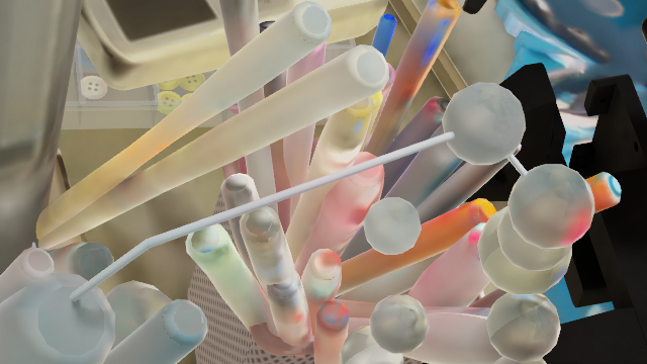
Could you figure out which of the translucent pen near 266,231 and pixel 299,314 is farther away? Format: JSON
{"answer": "pixel 299,314"}
From the camera, how far is pixel 213,68, in cm? Format: JSON
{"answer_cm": 49.3}
Need depth of pixel 517,86 from the camera. Report lengths in cm. Format: JSON
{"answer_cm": 41.2}
Which one is less deep in the scene, pixel 167,183 or pixel 603,107? Format: JSON
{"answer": "pixel 167,183"}
What is the depth value of pixel 209,89, in cm? Format: JSON
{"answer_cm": 24.6}
How far do you reckon pixel 299,314 is from the translucent pen near 266,231, in cm? Format: JSON
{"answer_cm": 5.5}
What is the depth value of pixel 303,362, in cm? Format: JSON
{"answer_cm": 36.2}
